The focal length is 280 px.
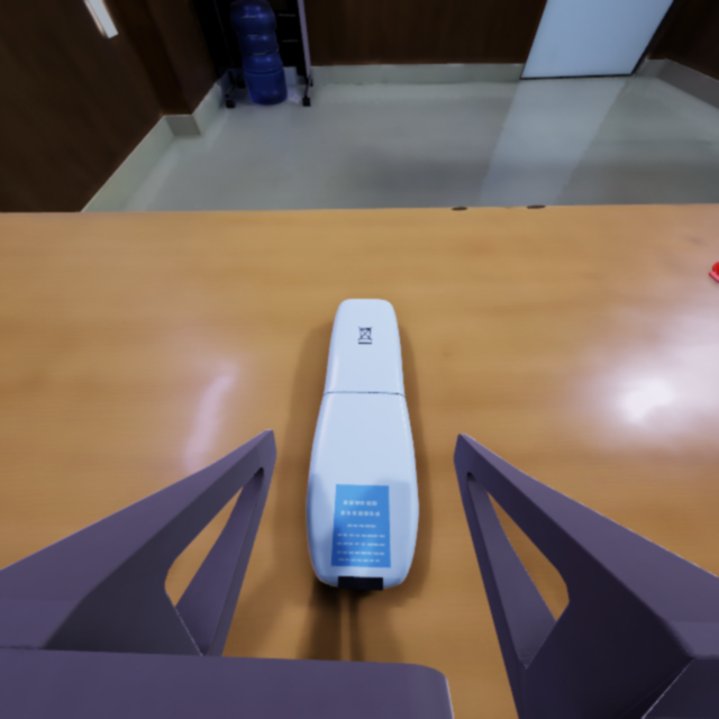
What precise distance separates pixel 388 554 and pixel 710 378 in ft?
0.754

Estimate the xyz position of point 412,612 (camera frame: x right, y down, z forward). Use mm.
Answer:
(23, 107, 117)

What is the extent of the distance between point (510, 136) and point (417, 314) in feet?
5.934

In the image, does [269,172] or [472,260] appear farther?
[269,172]

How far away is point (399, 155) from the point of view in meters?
1.320

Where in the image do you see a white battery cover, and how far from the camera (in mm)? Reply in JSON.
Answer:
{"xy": [369, 361], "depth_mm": 155}

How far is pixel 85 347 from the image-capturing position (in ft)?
0.625

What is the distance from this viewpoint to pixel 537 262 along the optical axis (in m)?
0.235

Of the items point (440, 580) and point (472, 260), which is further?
point (472, 260)

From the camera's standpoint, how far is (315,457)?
133mm

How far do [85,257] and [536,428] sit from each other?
1.218ft

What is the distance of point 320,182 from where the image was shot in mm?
1191

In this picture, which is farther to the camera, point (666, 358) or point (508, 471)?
point (666, 358)

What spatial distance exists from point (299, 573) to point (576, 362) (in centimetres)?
20.3

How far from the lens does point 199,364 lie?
0.600 ft

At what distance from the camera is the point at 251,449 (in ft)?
0.302

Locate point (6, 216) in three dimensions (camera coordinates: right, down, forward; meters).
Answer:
(-0.351, -0.142, 0.275)

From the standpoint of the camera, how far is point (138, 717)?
3.1 cm

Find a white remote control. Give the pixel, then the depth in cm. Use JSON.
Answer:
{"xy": [362, 528], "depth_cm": 11.8}
